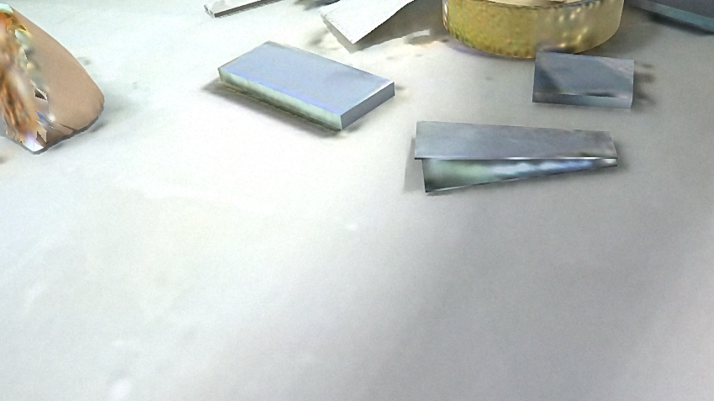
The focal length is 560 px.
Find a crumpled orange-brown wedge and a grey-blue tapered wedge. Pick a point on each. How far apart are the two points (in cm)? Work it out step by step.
Crumpled orange-brown wedge: at (60, 106), depth ≈ 22.7 cm
Grey-blue tapered wedge: at (505, 149), depth ≈ 19.1 cm
Difference in the image plane ≈ 17.2 cm
Depth difference = 22.7 - 19.1 = 3.6 cm
Total distance = sqrt(difference in the image plane^2 + depth difference^2) = sqrt(17.2^2 + 3.6^2) = 17.6 cm
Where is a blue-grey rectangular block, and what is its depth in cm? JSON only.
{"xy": [353, 95], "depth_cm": 22.8}
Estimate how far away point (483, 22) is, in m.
0.25
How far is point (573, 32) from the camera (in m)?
0.25
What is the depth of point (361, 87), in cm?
23.2
